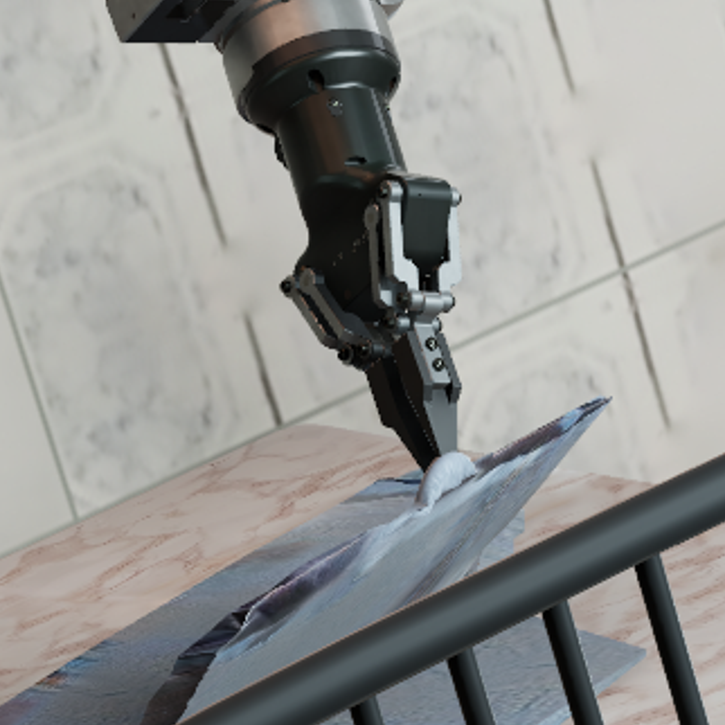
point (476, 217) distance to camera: 343 centimetres.
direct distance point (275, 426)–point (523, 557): 174 centimetres.
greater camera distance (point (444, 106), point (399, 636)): Point (444, 106).
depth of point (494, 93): 343 centimetres.
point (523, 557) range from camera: 162 centimetres.
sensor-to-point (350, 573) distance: 201 centimetres.
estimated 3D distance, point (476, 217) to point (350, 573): 143 centimetres.
